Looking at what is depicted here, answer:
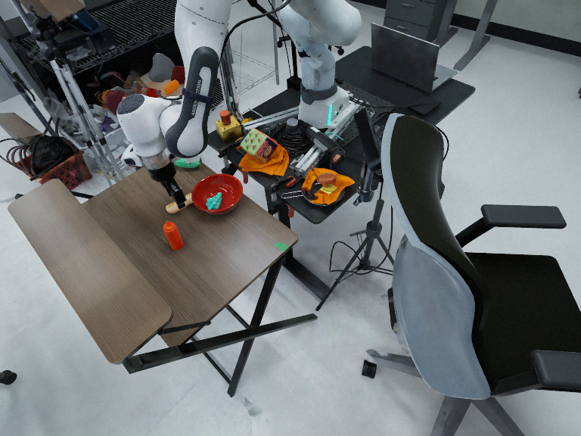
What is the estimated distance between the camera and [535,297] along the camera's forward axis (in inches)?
42.35

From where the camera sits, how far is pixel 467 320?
23.79 inches

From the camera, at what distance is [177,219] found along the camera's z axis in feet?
3.447

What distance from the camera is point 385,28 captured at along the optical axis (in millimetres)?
1327

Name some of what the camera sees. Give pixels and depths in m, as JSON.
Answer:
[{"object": "red bowl", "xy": [215, 182], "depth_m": 1.102}, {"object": "office chair", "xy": [460, 326], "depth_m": 0.643}, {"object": "orange cloth", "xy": [278, 160], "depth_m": 1.150}, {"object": "cable basket", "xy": [65, 164], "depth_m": 1.956}, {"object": "laptop", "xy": [412, 70], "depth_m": 1.382}, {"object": "bar clamp", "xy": [273, 188], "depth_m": 1.053}]

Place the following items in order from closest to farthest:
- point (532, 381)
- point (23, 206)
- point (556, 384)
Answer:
point (556, 384), point (532, 381), point (23, 206)

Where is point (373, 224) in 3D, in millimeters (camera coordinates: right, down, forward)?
(318, 25, 1284)

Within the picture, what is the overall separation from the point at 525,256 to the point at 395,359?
0.603 meters

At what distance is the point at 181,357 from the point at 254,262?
301mm

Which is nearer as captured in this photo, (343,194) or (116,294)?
(116,294)

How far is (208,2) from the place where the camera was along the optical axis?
0.660 meters

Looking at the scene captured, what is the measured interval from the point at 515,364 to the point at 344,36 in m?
1.046

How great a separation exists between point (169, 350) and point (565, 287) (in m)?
1.221

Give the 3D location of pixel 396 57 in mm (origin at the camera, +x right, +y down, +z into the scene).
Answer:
(443, -667, 1396)

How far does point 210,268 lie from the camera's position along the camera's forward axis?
0.939m

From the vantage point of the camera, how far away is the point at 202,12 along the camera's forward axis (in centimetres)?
66.8

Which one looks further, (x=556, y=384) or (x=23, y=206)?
(x=23, y=206)

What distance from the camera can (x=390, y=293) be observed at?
3.783 feet
